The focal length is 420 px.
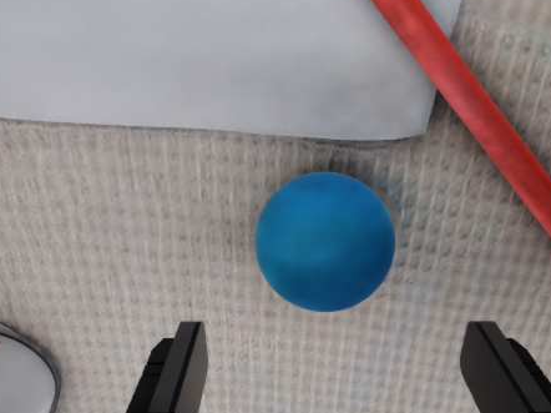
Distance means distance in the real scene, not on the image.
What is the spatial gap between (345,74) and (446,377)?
0.20 meters

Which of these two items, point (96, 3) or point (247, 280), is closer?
point (96, 3)

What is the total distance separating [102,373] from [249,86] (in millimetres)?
204

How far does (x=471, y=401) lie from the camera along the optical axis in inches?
10.72

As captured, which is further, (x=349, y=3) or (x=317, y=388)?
(x=317, y=388)

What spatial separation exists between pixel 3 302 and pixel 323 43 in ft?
0.75

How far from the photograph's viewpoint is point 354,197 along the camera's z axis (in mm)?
172

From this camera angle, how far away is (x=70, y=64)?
0.19m

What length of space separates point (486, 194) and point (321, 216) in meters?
0.10

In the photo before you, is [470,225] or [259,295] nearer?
[470,225]

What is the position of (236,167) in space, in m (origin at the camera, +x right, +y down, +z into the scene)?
(-0.019, -0.019, 0.213)

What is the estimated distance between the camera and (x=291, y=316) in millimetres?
249

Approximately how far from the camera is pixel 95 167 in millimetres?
216

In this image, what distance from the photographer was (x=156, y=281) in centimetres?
24.2

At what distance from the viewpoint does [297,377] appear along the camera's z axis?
268mm

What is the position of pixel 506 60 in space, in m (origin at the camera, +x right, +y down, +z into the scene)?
(0.103, -0.064, 0.187)

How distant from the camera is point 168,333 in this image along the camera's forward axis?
0.26 meters

